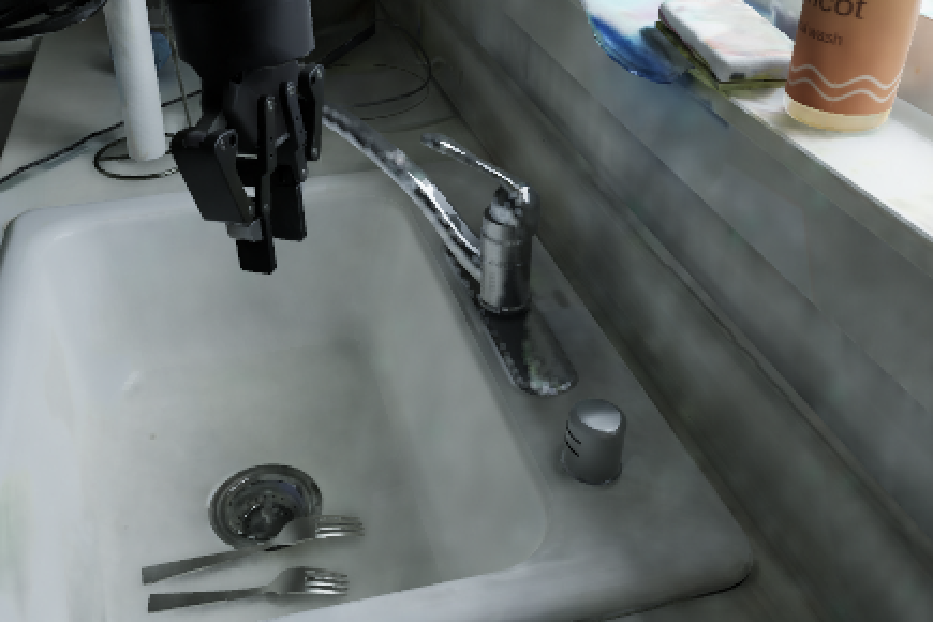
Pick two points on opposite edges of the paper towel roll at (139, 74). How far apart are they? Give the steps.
True span ≈ 4.8 cm
Edges: (115, 78), (156, 72)
Apparent span = √((156 - 115)² + (78 - 72)²) = 41 px
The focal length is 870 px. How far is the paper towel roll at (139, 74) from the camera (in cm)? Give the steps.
Distance = focal length · true span / apparent span = 870 · 4.8 / 41 = 101.9 cm
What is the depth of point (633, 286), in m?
0.79
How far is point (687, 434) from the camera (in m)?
0.70
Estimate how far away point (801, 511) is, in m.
0.58
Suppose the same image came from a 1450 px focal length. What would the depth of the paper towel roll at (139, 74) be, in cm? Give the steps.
Distance = focal length · true span / apparent span = 1450 · 4.8 / 41 = 169.8 cm
